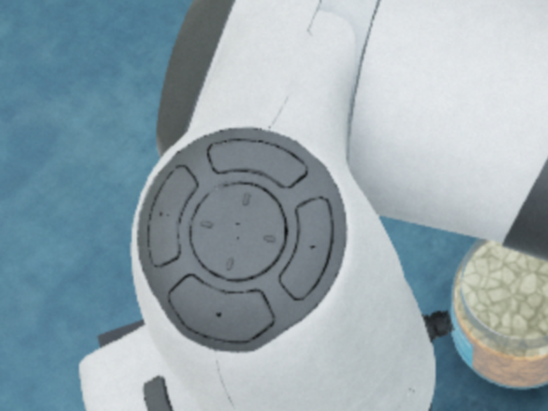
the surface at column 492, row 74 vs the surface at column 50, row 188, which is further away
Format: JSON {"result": "surface at column 50, row 188"}
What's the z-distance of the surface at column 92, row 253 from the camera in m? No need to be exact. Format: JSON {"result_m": 1.4}
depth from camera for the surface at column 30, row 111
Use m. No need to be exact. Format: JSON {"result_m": 1.4}
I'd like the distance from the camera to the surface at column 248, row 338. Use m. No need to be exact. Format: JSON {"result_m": 0.9}
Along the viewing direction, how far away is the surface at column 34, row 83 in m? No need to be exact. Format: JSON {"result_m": 1.4}
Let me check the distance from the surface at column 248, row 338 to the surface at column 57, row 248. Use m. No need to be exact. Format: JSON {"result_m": 0.5}
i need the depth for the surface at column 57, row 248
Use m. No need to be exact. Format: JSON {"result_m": 1.4}
